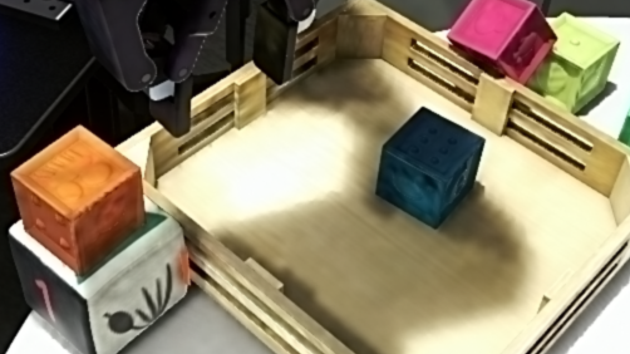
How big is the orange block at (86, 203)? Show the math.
Actual size ≈ 7.4 cm
Edge pixels: (41, 151), (120, 243)
Apparent size = sqrt((120 - 41)^2 + (243 - 151)^2) = 121 px
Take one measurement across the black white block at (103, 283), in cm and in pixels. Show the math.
Actual size ≈ 10.9 cm
Edge pixels: (25, 300), (188, 265)
Apparent size = sqrt((188 - 25)^2 + (300 - 265)^2) = 167 px
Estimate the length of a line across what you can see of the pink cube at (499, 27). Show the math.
Actual size ≈ 7.4 cm
Edge pixels: (466, 8), (546, 55)
Apparent size = sqrt((546 - 466)^2 + (55 - 8)^2) = 93 px
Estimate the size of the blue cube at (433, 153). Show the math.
Actual size ≈ 7.6 cm
Edge pixels: (401, 210), (453, 121)
Apparent size = sqrt((453 - 401)^2 + (210 - 121)^2) = 103 px
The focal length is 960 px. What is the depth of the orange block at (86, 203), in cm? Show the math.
Depth = focal length * actual size / apparent size = 960 * 7.4 / 121 = 58.7 cm
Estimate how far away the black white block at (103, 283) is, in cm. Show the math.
Depth = focal length * actual size / apparent size = 960 * 10.9 / 167 = 62.7 cm
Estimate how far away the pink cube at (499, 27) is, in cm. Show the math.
Depth = focal length * actual size / apparent size = 960 * 7.4 / 93 = 76.4 cm
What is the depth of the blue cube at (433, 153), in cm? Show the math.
Depth = focal length * actual size / apparent size = 960 * 7.6 / 103 = 70.8 cm
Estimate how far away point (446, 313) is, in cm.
64.4
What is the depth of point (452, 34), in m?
0.764
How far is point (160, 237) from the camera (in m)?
0.589
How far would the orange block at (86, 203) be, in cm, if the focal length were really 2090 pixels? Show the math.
Depth = focal length * actual size / apparent size = 2090 * 7.4 / 121 = 127.8 cm
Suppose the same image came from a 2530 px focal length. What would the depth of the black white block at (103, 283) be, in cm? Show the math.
Depth = focal length * actual size / apparent size = 2530 * 10.9 / 167 = 165.1 cm
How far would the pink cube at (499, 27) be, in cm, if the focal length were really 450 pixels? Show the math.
Depth = focal length * actual size / apparent size = 450 * 7.4 / 93 = 35.8 cm
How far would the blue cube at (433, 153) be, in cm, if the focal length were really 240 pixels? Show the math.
Depth = focal length * actual size / apparent size = 240 * 7.6 / 103 = 17.7 cm
